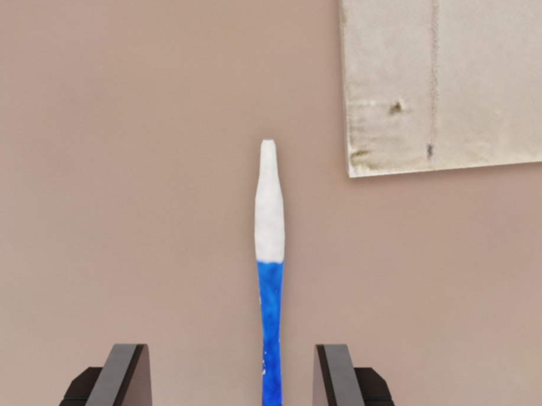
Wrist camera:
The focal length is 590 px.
Operator: How far from the camera would you say the spot at pixel (454, 126) is?
1: 50 millimetres 2: 174 millimetres 3: 115 millimetres 4: 76 millimetres
Robot: 2: 174 millimetres
Operator: depth of the spot at pixel (450, 51)
1: 167 millimetres 2: 247 millimetres
Robot: 1: 167 millimetres
Operator: Tell me how far into the scene the spot at pixel (459, 95) sits, measured from the camera.
1: 100 millimetres 2: 58 millimetres 3: 171 millimetres
Robot: 3: 171 millimetres
Operator: What's the depth of the spot at pixel (358, 155) in this frame?
1: 176 millimetres 2: 1638 millimetres 3: 779 millimetres 4: 370 millimetres
Robot: 1: 176 millimetres
Operator: is the spot at pixel (465, 152) closer than 78 millimetres to the camera
1: No 2: Yes
Robot: 1: No
